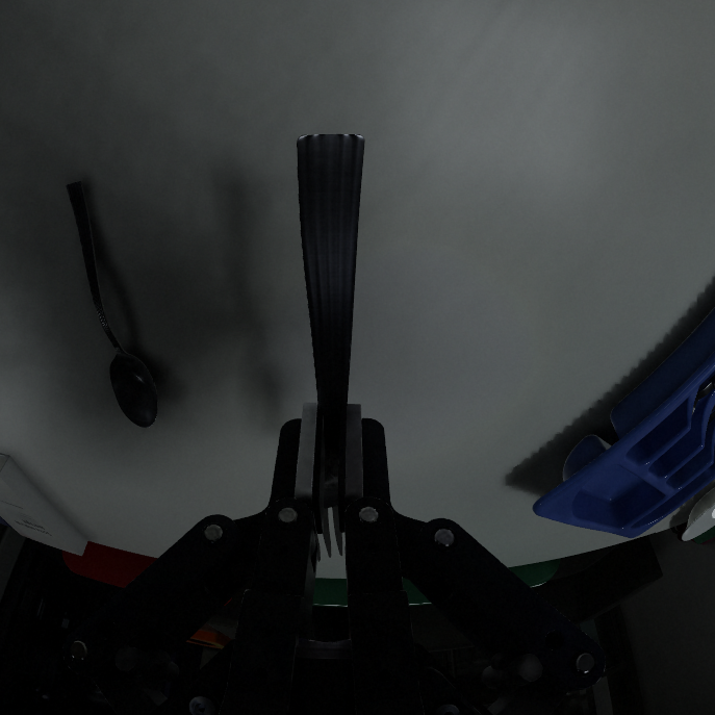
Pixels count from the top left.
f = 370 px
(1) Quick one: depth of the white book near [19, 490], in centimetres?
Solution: 34.3 centimetres from the camera.
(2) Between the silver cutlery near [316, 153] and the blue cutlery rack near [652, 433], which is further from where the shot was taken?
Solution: the blue cutlery rack
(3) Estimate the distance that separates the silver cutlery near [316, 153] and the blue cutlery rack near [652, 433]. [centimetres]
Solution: It's about 36.1 centimetres.
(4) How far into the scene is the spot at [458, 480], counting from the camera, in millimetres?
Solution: Roughly 330 millimetres.
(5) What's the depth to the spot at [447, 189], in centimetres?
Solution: Looks like 17.4 centimetres.
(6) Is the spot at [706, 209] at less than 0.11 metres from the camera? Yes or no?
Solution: no
